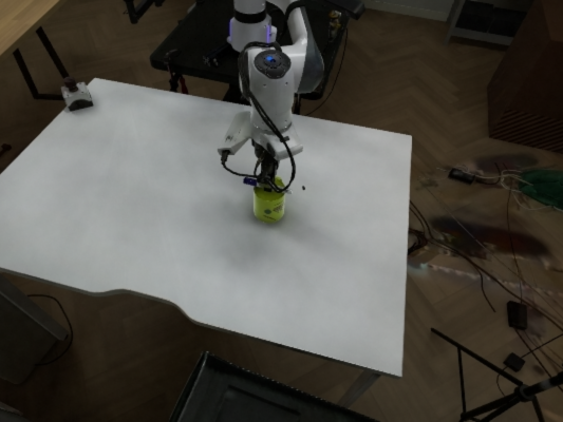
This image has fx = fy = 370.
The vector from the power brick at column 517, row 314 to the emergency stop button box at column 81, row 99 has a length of 193.8 cm.
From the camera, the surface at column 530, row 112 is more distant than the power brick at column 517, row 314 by 55.1 cm.
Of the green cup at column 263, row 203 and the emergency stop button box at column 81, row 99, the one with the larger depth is the emergency stop button box.
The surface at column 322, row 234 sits 100.8 cm from the camera.
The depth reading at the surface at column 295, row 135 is 77.9 cm.
